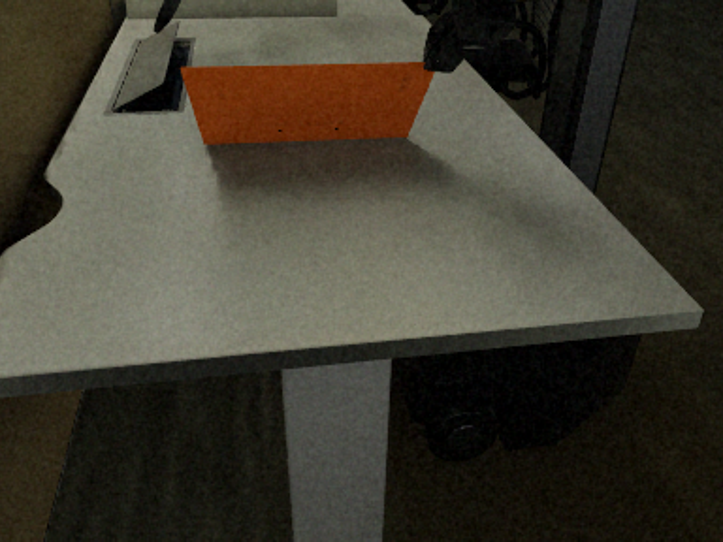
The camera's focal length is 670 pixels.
Q1. How far off is the point at [373, 524] from whoever took this picture? I need it in meters.
A1. about 1.10 m

Q2. The orange folder at [223, 91] nearer to the lens than the point at [562, 64]?
A2. yes

Q3. How far does the point at [332, 83] lie from the point of view of this shot? I need it in meters.
A3. about 0.93 m

